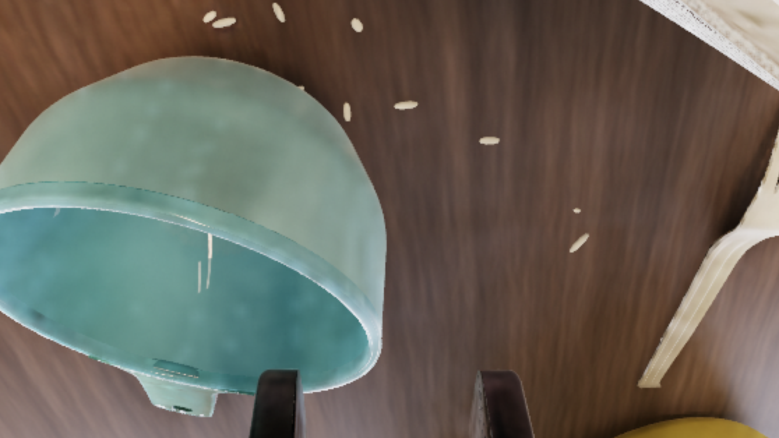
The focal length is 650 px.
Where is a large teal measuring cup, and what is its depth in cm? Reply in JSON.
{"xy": [94, 228], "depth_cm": 17.5}
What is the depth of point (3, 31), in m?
0.160
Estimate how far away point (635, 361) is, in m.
0.277
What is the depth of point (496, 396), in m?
0.105
